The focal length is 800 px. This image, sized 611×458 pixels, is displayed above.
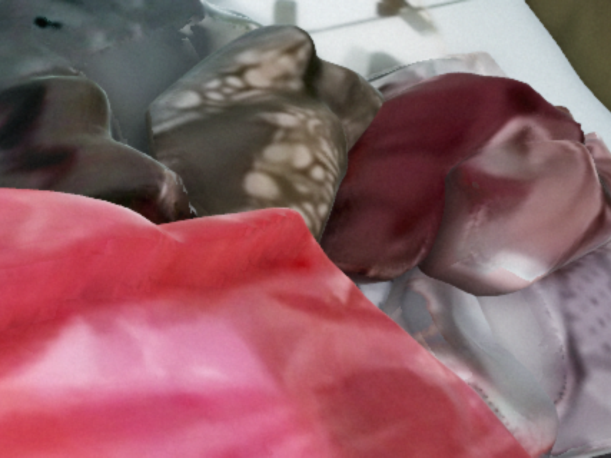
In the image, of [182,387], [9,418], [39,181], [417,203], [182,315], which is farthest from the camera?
[417,203]

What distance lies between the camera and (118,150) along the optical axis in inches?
10.70

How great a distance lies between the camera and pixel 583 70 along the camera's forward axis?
436 millimetres

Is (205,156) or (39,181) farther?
(205,156)

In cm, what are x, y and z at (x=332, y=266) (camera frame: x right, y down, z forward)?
(0.9, 1.3, 26.9)

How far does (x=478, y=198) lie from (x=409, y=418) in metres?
0.106

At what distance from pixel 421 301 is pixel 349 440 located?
0.341ft

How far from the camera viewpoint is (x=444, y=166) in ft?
1.110

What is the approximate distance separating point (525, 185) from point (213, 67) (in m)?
0.137

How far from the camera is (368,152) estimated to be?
13.61 inches

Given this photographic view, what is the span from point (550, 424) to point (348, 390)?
0.286 ft

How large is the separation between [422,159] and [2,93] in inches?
6.69

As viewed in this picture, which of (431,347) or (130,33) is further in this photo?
(130,33)

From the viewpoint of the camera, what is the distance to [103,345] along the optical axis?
19.5 cm

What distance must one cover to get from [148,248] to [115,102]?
146mm

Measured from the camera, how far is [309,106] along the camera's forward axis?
1.084ft

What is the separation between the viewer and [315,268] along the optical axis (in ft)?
0.863

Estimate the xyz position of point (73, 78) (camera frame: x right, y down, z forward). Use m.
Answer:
(-0.085, -0.056, 0.298)

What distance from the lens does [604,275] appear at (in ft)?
1.066

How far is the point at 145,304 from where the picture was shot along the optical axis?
213 millimetres

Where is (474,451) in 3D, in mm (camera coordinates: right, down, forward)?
(52, 69, 246)

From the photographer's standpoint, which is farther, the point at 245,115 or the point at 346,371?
the point at 245,115

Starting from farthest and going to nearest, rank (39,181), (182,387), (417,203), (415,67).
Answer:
(415,67), (417,203), (39,181), (182,387)
